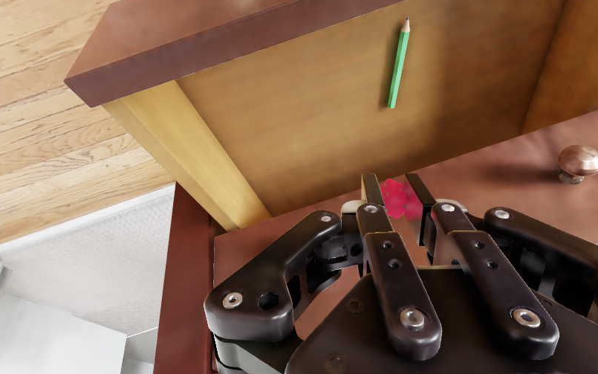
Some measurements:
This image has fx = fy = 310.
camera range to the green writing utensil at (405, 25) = 23 centimetres
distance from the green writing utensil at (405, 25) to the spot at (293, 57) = 9 centimetres
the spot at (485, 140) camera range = 37 centimetres
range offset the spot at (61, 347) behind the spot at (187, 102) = 113 centimetres
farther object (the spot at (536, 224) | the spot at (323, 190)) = the spot at (323, 190)
